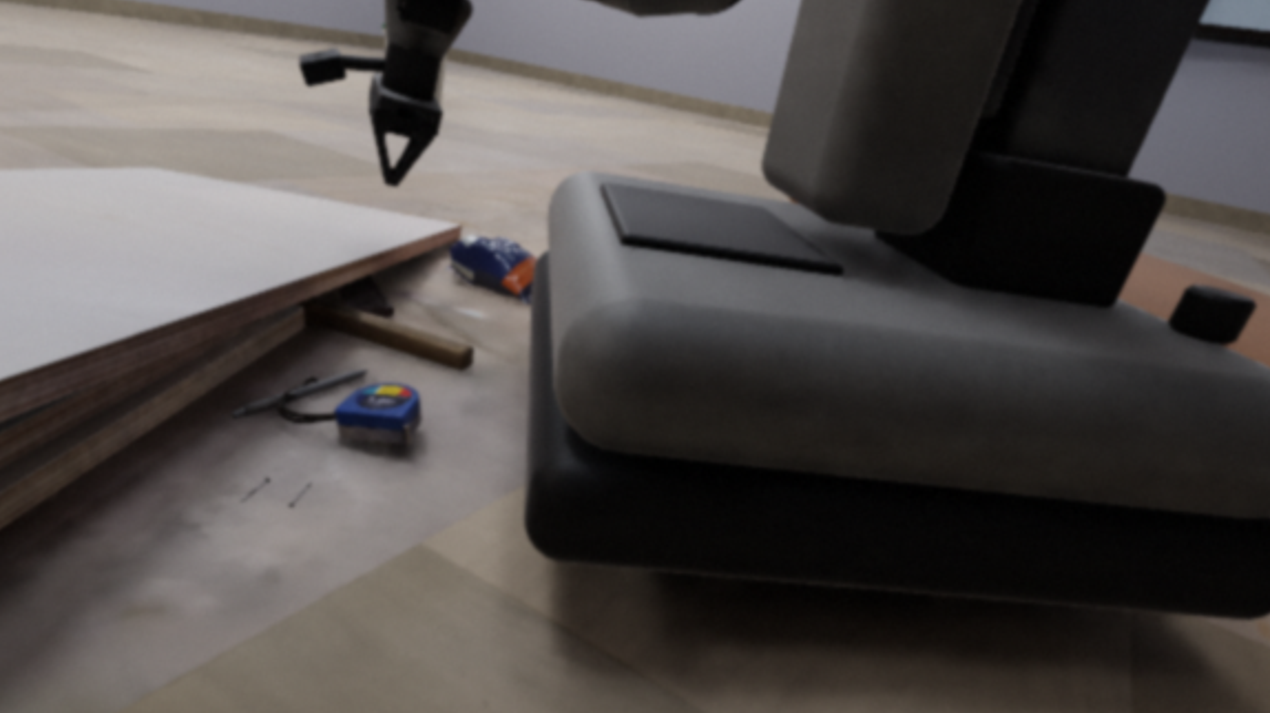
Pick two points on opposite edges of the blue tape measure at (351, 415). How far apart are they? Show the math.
Physical size ≈ 11.2 cm
Opposite edges: (281, 415), (422, 415)
Size in pixels = 422 − 281 = 141 px
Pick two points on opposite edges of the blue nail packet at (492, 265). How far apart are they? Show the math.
Physical size ≈ 8.1 cm
Opposite edges: (484, 292), (502, 237)
Size in pixels = √((502 − 484)² + (292 − 237)²) = 58 px
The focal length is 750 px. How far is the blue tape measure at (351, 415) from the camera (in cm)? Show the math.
Depth = focal length × physical size ÷ size in pixels = 750 × 11.2 ÷ 141 = 59.6 cm
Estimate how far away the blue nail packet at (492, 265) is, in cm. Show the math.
Depth = focal length × physical size ÷ size in pixels = 750 × 8.1 ÷ 58 = 104.7 cm
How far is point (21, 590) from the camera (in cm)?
41.1
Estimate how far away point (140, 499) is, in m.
0.50
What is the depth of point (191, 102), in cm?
205.1
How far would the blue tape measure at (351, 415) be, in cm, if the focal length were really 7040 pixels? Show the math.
Depth = focal length × physical size ÷ size in pixels = 7040 × 11.2 ÷ 141 = 559.2 cm
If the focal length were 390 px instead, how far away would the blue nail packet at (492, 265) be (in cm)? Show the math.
Depth = focal length × physical size ÷ size in pixels = 390 × 8.1 ÷ 58 = 54.5 cm
